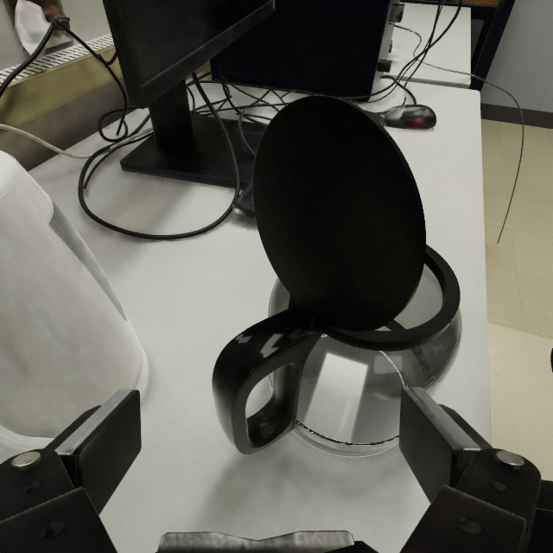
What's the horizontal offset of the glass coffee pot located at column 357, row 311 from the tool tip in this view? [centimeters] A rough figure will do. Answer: 4cm to the right
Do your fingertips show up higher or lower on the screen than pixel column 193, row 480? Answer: higher
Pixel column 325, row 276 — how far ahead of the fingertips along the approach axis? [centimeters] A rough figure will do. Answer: 6cm
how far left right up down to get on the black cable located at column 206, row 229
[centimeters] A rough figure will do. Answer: 10cm to the left; 6cm up
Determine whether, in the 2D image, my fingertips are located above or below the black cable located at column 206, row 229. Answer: below
